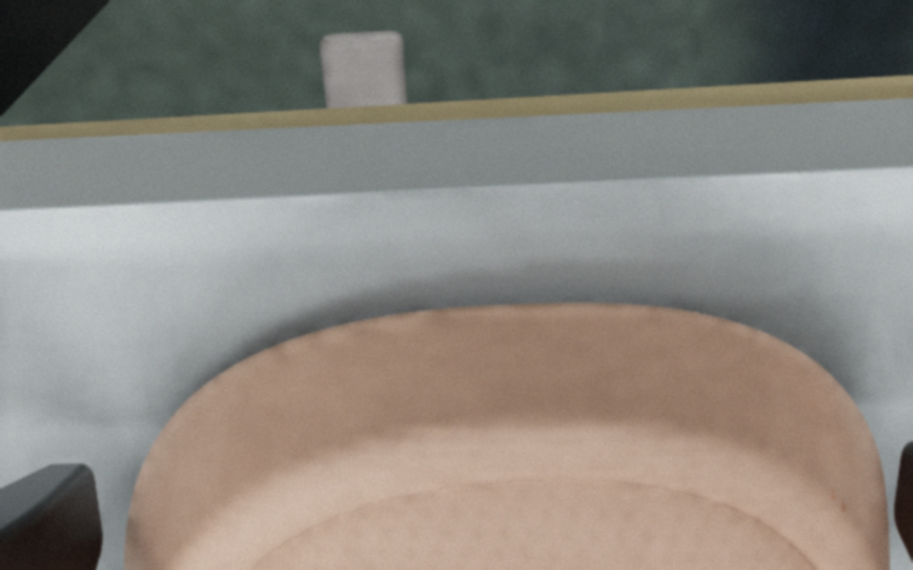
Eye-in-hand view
how far till the fingertips are even with the spot at (x=547, y=255)
(Unit: cm) Digits only.
Answer: 0.6
From the tips of the fingers, how far forward along the approach axis is the spot at (x=709, y=284)? (Unit: cm) Digits only.
Answer: 0.7
Alignment to the spot at (x=709, y=284), two components please: lateral and vertical. (Unit: cm) Digits only. Positive means right and down.
Answer: 2.3, -2.2
